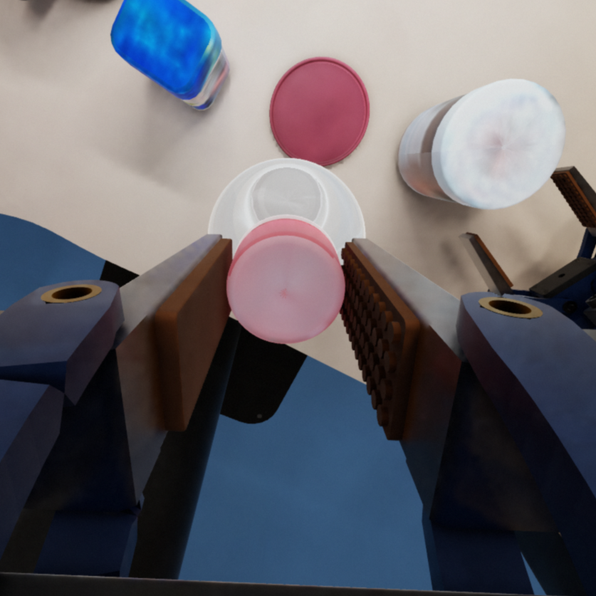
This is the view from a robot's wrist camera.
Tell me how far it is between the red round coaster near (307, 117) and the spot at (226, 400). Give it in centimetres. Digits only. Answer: 70.2
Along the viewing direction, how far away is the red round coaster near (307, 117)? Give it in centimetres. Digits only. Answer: 32.4
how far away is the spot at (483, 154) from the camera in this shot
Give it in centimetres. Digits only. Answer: 24.4
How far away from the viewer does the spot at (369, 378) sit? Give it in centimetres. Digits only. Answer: 6.5
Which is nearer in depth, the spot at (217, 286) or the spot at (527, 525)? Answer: spot at (527, 525)
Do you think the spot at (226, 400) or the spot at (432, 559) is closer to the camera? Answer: spot at (432, 559)
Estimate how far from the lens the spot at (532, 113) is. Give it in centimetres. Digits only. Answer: 23.7
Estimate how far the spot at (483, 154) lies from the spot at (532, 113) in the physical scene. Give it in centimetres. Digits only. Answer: 3.7
